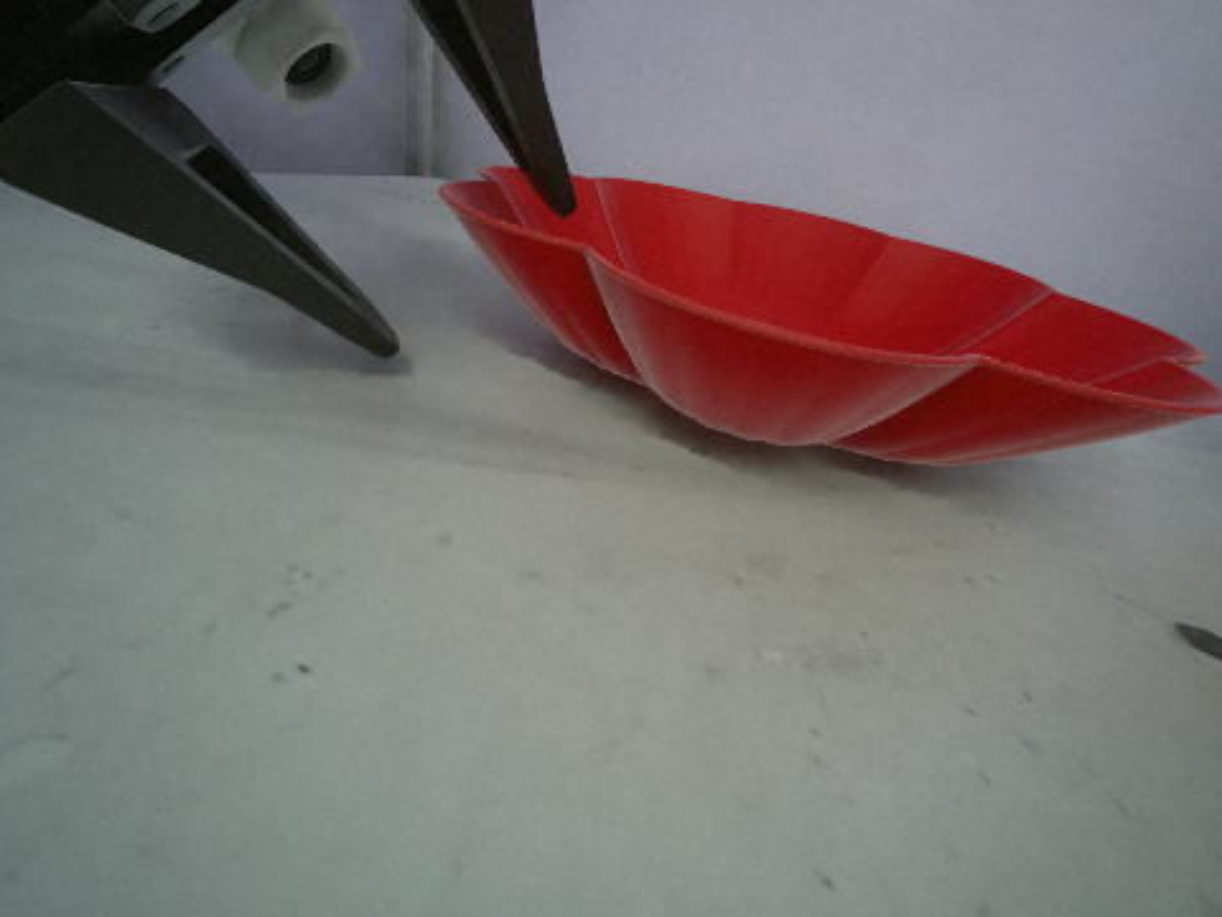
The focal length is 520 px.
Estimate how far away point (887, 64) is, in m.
0.339
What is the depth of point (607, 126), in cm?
43.7
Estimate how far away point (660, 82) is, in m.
0.405
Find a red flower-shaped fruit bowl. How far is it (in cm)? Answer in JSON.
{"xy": [910, 360], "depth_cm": 9.2}
